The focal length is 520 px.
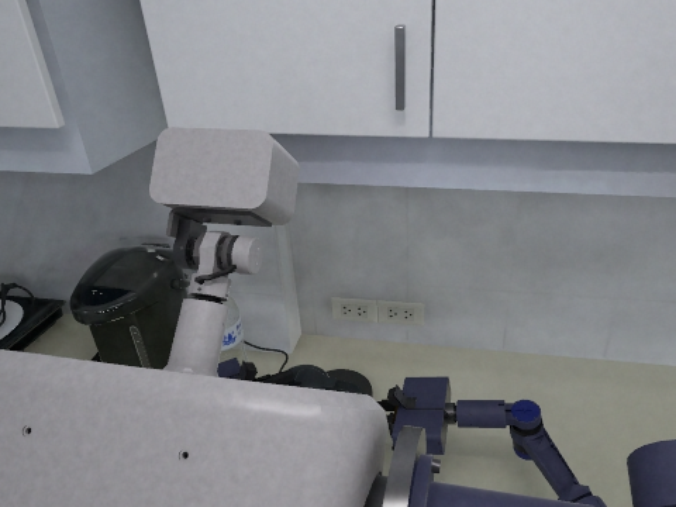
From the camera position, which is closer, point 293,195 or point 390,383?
point 293,195

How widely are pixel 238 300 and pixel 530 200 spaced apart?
732 millimetres

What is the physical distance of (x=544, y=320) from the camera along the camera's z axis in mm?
1226

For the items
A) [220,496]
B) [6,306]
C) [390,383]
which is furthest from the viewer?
[6,306]

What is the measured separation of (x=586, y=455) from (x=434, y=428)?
0.39 meters

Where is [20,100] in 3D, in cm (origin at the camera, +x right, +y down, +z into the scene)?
(-46.3, -22.4, 80.4)

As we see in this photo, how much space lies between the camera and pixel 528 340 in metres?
1.26

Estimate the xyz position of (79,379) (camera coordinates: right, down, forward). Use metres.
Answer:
(-0.174, 0.086, 0.369)

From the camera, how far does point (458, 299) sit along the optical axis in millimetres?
1255

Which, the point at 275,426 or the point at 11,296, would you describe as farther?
the point at 11,296

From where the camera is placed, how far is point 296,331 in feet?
4.53

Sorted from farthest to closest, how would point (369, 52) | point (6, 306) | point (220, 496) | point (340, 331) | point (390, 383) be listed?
point (6, 306) → point (340, 331) → point (390, 383) → point (369, 52) → point (220, 496)

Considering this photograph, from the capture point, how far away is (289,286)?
130.6 centimetres

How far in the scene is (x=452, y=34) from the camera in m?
0.61

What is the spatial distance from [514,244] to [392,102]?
60.9 cm

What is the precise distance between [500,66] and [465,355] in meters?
0.84

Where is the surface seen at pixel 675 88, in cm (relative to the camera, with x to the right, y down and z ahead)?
(39.8, -19.6, 57.9)

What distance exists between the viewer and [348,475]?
0.34 m

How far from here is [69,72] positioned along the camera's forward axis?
825 millimetres

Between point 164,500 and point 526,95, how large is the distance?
1.868 feet

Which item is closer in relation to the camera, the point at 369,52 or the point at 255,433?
the point at 255,433

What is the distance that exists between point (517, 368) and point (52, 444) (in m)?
1.09

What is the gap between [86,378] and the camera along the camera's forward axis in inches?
14.51
